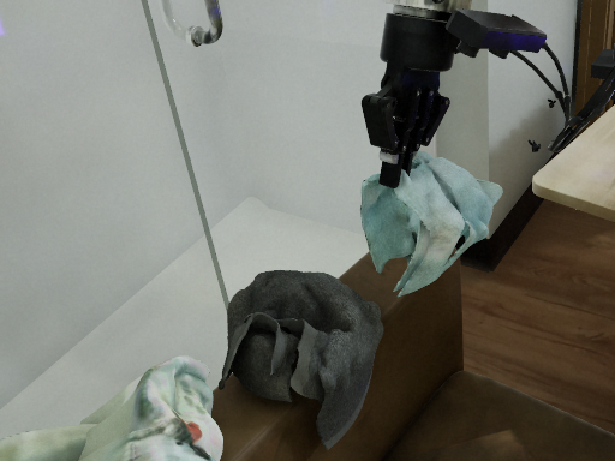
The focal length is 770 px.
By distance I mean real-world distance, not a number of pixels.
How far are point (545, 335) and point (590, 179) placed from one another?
0.87 metres

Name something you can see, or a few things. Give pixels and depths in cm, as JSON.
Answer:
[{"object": "light blue cloth", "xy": [451, 199], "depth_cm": 84.1}, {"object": "dark gray cloth", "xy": [290, 298], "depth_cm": 89.9}]

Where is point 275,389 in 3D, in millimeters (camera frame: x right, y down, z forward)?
(-36, 179, 865)

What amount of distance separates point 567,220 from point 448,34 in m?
1.62

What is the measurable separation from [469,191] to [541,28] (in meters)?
1.30

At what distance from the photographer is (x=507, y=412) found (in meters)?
1.11

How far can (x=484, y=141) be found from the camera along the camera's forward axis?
1.87 m

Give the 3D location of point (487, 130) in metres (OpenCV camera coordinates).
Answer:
(0.431, -0.241, 1.851)

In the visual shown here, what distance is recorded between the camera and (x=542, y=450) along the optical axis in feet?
3.41

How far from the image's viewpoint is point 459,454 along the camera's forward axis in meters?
1.06

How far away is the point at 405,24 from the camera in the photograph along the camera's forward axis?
743 millimetres

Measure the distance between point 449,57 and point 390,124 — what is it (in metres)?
0.09

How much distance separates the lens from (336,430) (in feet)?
2.99

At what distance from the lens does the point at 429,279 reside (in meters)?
0.90

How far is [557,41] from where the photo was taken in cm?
210.9

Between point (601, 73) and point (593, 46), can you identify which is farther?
point (593, 46)

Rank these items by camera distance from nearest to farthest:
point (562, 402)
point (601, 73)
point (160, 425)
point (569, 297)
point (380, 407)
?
point (160, 425)
point (380, 407)
point (601, 73)
point (562, 402)
point (569, 297)

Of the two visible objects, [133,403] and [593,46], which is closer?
[133,403]
